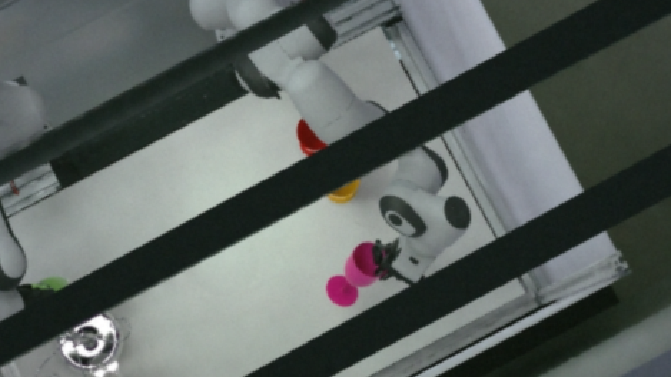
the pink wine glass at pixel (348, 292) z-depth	4.01 m
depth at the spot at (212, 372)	4.13 m
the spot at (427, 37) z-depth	4.09 m
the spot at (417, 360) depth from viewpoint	4.16 m
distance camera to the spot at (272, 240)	4.16 m
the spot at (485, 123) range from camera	3.90 m
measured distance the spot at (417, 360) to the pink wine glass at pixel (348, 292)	0.28 m
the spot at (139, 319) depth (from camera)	4.14 m
